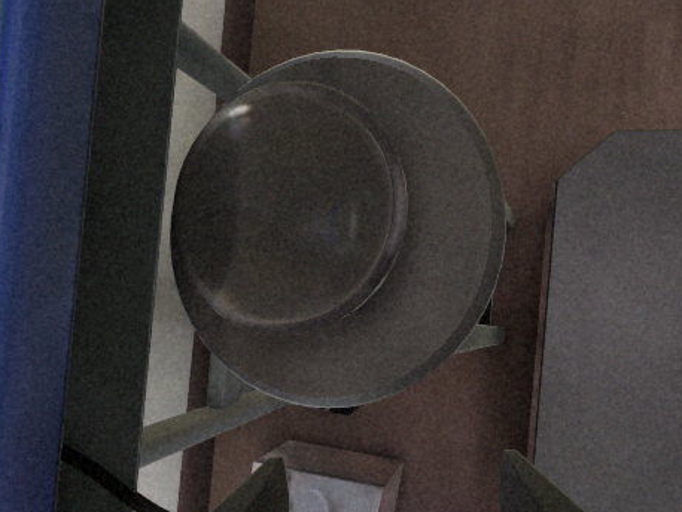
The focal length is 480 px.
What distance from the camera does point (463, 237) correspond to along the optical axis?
0.972 ft

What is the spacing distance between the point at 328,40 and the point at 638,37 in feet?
1.855

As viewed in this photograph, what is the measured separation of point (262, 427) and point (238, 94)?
76.4 cm

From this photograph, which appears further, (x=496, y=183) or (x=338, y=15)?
(x=338, y=15)

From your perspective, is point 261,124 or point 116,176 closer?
point 116,176

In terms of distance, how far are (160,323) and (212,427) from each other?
0.251 meters

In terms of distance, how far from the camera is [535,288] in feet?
2.643

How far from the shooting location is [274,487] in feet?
0.314

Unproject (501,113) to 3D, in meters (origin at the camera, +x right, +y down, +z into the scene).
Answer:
(0.289, -0.255, 0.857)

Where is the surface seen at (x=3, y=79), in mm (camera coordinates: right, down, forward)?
(-80, -42, 128)

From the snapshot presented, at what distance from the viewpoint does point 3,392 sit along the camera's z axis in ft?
0.413

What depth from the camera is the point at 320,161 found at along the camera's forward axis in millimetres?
323

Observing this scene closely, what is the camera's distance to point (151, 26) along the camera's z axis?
0.903 feet

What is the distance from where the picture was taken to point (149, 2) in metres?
0.277

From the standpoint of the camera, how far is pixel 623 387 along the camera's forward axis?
1.726ft

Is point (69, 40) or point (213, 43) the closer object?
point (69, 40)

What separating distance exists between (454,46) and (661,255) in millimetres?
560
